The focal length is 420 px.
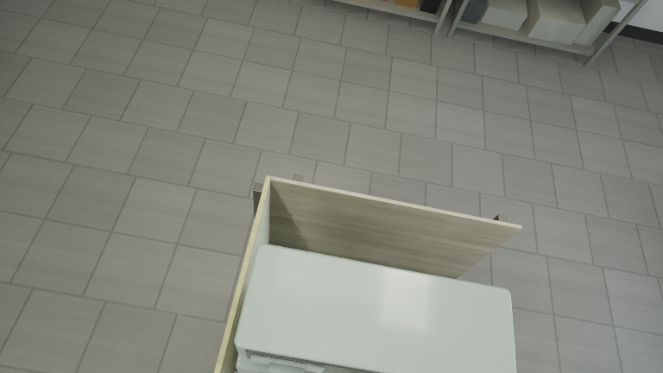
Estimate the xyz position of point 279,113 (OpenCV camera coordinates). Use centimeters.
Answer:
(-29.9, -41.8, 241.7)

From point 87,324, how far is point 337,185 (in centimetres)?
128.9

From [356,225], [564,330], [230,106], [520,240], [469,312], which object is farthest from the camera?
[230,106]

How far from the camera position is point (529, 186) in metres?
2.41

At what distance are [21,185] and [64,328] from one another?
0.75m

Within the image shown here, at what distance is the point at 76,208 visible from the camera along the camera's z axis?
1.98m

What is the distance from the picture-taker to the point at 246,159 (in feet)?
7.34

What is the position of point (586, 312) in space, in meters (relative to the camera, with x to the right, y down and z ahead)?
(1.253, 0.621, 2.073)

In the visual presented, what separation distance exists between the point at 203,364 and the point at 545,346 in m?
1.54

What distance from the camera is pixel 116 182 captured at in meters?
2.07

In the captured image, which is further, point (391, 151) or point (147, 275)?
point (391, 151)

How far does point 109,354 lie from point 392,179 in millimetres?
1544

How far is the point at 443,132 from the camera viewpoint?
251.4cm

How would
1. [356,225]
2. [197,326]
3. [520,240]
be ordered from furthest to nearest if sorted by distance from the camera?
[520,240] > [197,326] > [356,225]

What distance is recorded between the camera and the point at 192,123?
7.559 ft

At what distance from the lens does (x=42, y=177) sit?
6.672 feet

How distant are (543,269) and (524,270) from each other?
0.349ft

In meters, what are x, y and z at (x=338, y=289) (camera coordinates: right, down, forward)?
(0.010, 0.143, 0.587)

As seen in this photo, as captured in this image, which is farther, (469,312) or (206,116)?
(206,116)

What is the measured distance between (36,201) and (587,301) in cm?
270.3

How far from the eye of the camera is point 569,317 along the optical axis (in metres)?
2.05

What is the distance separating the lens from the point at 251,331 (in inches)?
21.42

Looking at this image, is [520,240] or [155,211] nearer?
[155,211]
